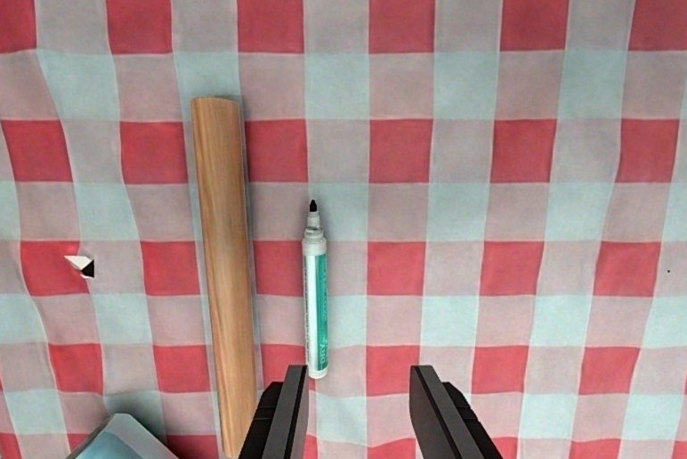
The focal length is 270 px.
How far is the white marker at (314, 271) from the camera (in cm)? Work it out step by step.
True span ≈ 12.5 cm
Edges: (312, 199), (317, 378)
Span in the image = sqrt((317 - 312)^2 + (378 - 199)^2) = 179 px
Distance = focal length * true span / span in the image = 270 * 12.5 / 179 = 18.9 cm
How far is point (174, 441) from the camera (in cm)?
21.9
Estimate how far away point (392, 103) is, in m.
0.17
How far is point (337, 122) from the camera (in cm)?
17.3
